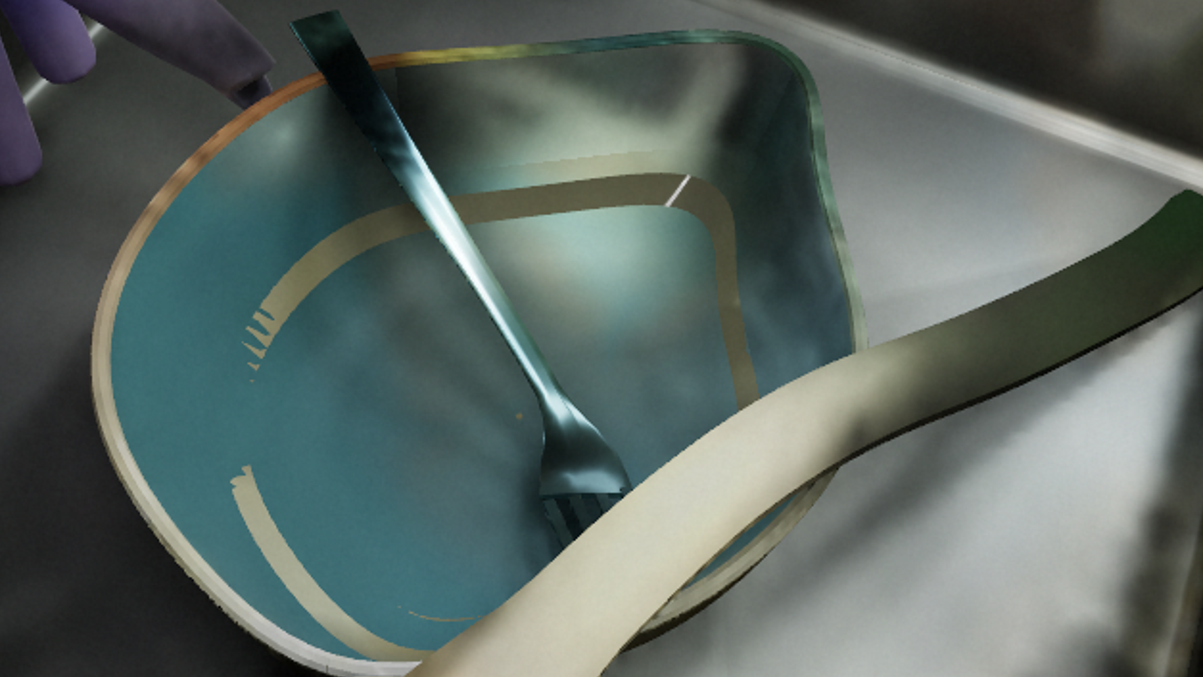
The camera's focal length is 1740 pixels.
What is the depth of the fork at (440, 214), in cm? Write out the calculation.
Real span ≈ 14.8 cm
Endpoints: (334, 9), (588, 498)
Apparent span = √((588 − 334)² + (498 − 9)²) = 551 px
Depth = focal length × real span / apparent span = 1740 × 14.8 / 551 = 46.7 cm
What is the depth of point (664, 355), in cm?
48.5
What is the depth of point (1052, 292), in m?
0.49
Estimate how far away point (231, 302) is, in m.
0.44
